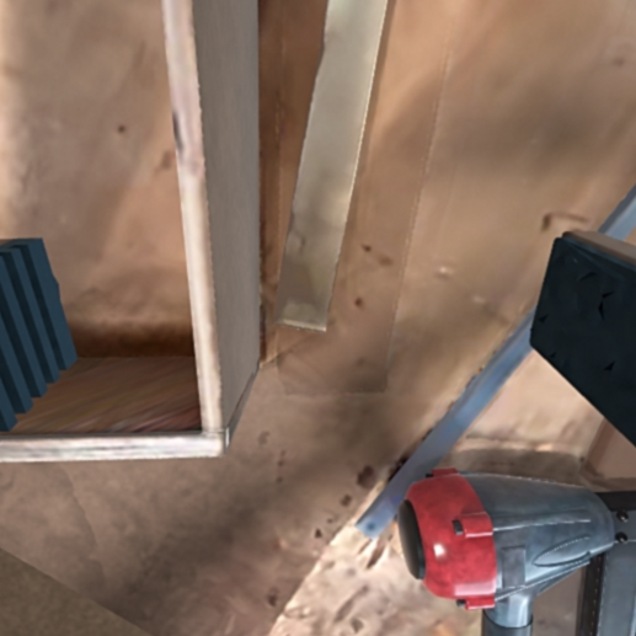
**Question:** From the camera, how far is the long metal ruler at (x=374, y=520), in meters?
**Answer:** Roughly 0.417 meters.

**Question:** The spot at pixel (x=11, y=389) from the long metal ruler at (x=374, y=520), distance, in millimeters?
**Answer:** It's about 420 millimeters.

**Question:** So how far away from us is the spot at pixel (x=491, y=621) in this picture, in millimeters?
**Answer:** The camera is 383 millimeters from the spot at pixel (x=491, y=621).

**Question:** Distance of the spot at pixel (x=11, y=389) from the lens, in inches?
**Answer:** Estimated at 2.4 inches.

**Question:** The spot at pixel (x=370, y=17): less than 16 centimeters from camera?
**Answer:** No

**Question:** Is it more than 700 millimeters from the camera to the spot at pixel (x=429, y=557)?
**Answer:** No

